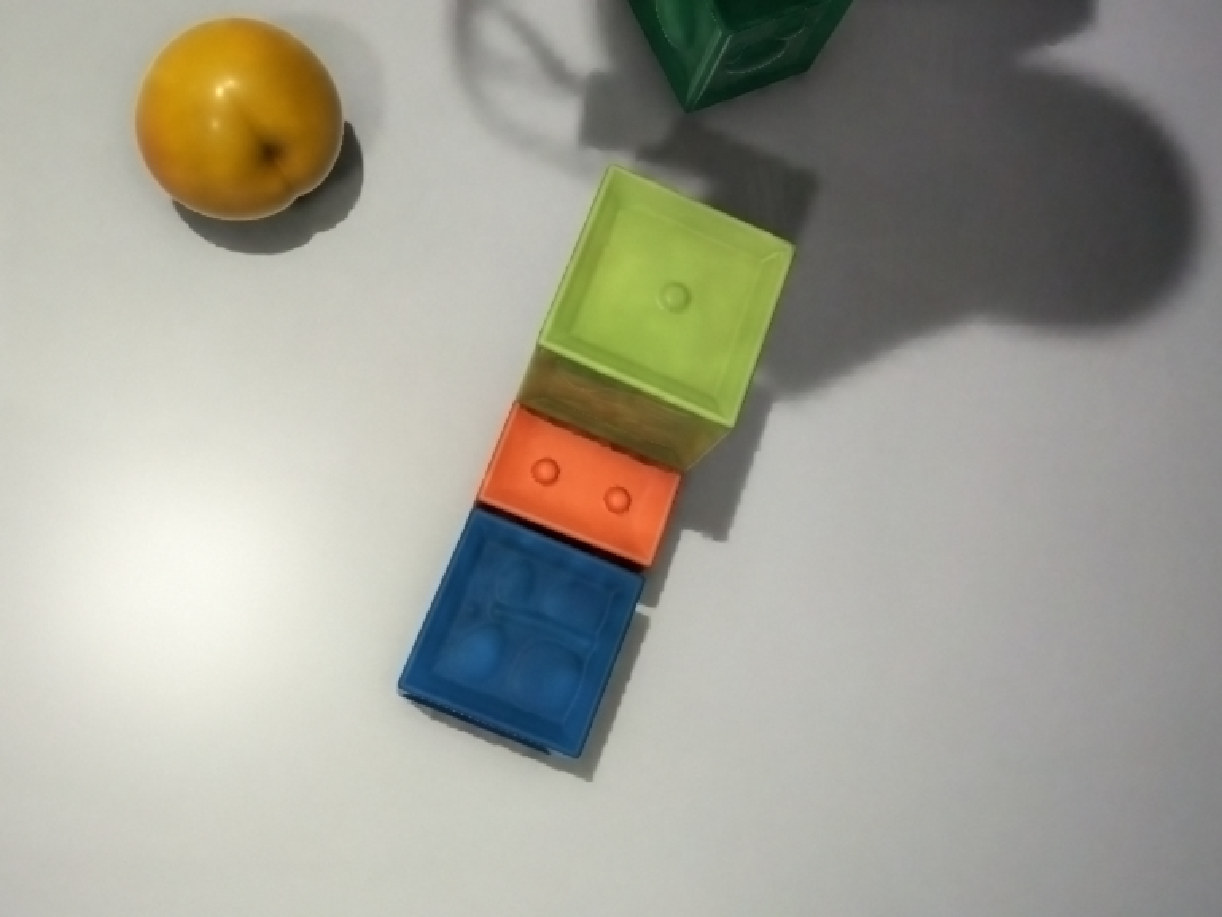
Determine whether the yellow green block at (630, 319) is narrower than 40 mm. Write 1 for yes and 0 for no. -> 0
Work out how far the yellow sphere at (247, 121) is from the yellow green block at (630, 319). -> The distance from the yellow sphere at (247, 121) to the yellow green block at (630, 319) is 135 mm.
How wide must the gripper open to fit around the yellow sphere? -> A grasp on the yellow sphere requires a jaw opening of about 61 mm.
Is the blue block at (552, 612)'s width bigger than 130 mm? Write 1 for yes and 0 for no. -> 0
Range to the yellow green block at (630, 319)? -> From where the picture was taken, the yellow green block at (630, 319) is about 303 mm away.
